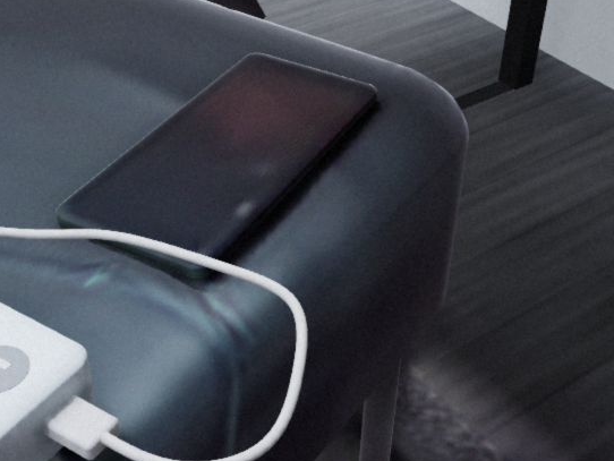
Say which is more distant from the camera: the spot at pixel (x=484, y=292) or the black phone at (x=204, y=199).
the spot at pixel (x=484, y=292)

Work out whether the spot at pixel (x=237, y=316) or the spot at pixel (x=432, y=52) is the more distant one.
the spot at pixel (x=432, y=52)

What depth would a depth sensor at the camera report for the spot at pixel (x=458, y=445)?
868 millimeters

